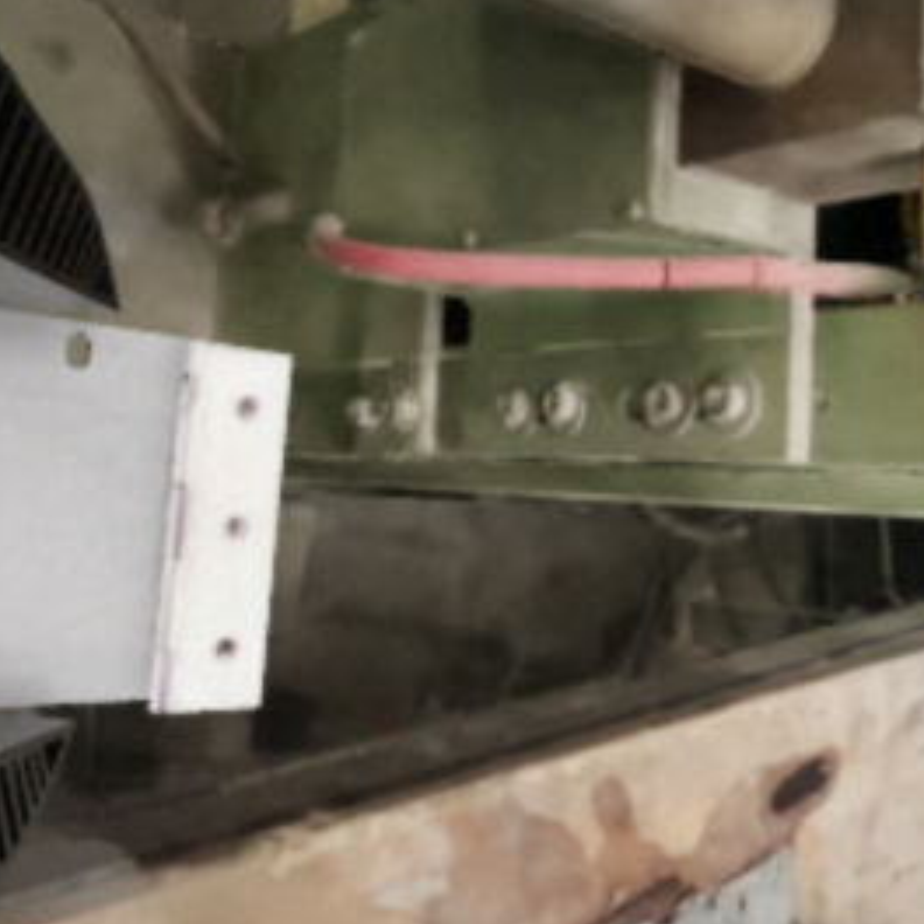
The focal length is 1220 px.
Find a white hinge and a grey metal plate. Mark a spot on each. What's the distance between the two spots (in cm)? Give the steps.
White hinge: pixel (225, 572), depth ~ 19.5 cm
Grey metal plate: pixel (5, 568), depth ~ 17.6 cm
Offset in the image plane ~ 2.8 cm
Depth offset = 19.5 - 17.6 = 1.9 cm
Distance = sqrt(offset in the image plane**2 + depth offset**2) = sqrt(2.8**2 + 1.9**2) = 3.4 cm
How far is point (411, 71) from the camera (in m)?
0.651
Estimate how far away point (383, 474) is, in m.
0.864
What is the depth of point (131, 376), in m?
0.190
